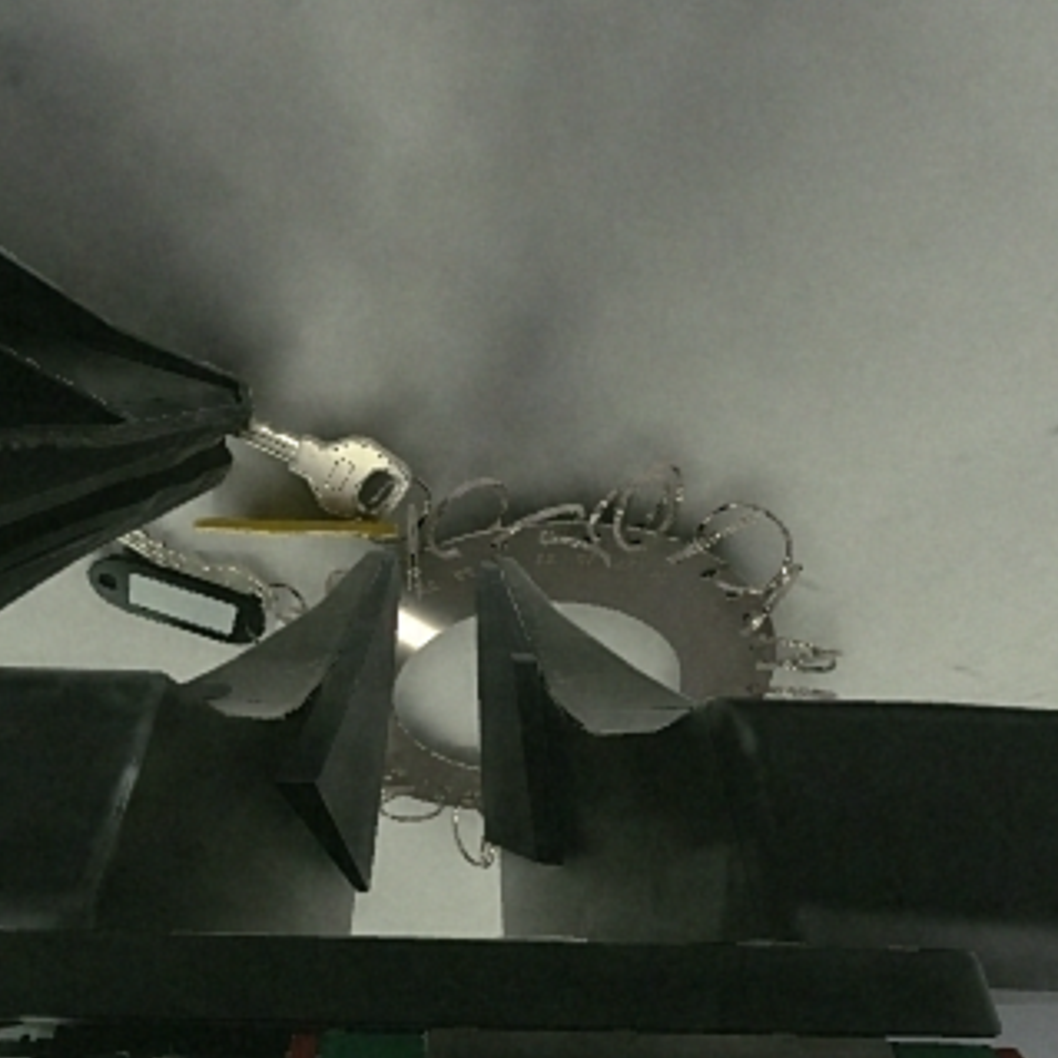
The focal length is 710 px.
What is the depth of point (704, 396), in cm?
16.0
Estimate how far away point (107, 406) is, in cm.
12.1
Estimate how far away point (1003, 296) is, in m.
0.144
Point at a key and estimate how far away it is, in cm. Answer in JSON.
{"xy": [333, 472], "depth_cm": 16.1}
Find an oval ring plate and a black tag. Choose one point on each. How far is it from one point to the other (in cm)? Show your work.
Oval ring plate: at (708, 648), depth ≈ 20.1 cm
Black tag: at (233, 611), depth ≈ 19.6 cm
Offset across the image ≈ 13.3 cm
Depth offset = 20.1 − 19.6 = 0.5 cm
Total distance = √(offset across the image² + depth offset²) = √(13.3² + 0.5²) = 13.3 cm
